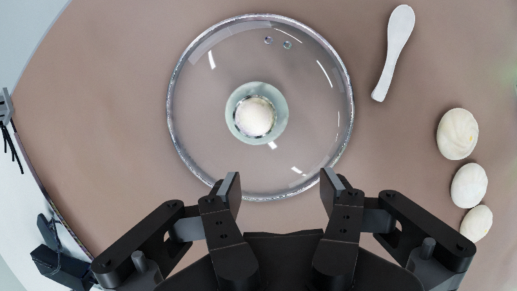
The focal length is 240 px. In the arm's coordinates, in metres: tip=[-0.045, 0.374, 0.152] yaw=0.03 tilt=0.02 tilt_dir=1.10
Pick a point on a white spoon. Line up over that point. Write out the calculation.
White spoon: pixel (403, 25)
Going straight down, the gripper lands at: (277, 143)
Gap right in the picture ≈ 0.182 m
Gap up in the picture ≈ 0.147 m
Picture right, in the arm's axes = (cos(yaw), sin(yaw)) = (cos(0.03), sin(0.03)) = (1.000, 0.030)
Picture up, in the arm's axes = (-sin(yaw), cos(yaw)) = (-0.030, 1.000)
Move = gap right × picture right + gap up × picture up = 0.182 × (1.000, 0.030) + 0.147 × (-0.030, 1.000) = (0.178, 0.152) m
New position = tip + move = (-0.045, 0.374) + (0.178, 0.152) = (0.133, 0.526) m
Length of the move = √(0.178² + 0.152²) = 0.234 m
Already lined up (within 0.02 m)? 0.234 ≥ 0.02, so no
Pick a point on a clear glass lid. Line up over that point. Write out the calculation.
Clear glass lid: pixel (236, 115)
Going straight down, the gripper lands at: (277, 143)
Gap right in the picture ≈ -0.039 m
Gap up in the picture ≈ 0.038 m
Picture right, in the arm's axes = (cos(yaw), sin(yaw)) = (cos(0.03), sin(0.03)) = (1.000, 0.030)
Picture up, in the arm's axes = (-sin(yaw), cos(yaw)) = (-0.030, 1.000)
Move = gap right × picture right + gap up × picture up = -0.039 × (1.000, 0.030) + 0.038 × (-0.030, 1.000) = (-0.040, 0.037) m
New position = tip + move = (-0.045, 0.374) + (-0.040, 0.037) = (-0.085, 0.411) m
Length of the move = √((-0.040)² + 0.037²) = 0.054 m
Already lined up (within 0.02 m)? 0.054 ≥ 0.02, so no
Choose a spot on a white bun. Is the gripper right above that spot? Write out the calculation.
White bun: pixel (480, 220)
Going straight down, the gripper lands at: (277, 143)
Gap right in the picture ≈ 0.371 m
Gap up in the picture ≈ -0.174 m
Picture right, in the arm's axes = (cos(yaw), sin(yaw)) = (cos(0.03), sin(0.03)) = (1.000, 0.030)
Picture up, in the arm's axes = (-sin(yaw), cos(yaw)) = (-0.030, 1.000)
Move = gap right × picture right + gap up × picture up = 0.371 × (1.000, 0.030) + (-0.174) × (-0.030, 1.000) = (0.376, -0.163) m
New position = tip + move = (-0.045, 0.374) + (0.376, -0.163) = (0.331, 0.211) m
Length of the move = √(0.376² + (-0.163)²) = 0.410 m
Lined up (within 0.02 m)? 0.410 ≥ 0.02, so no
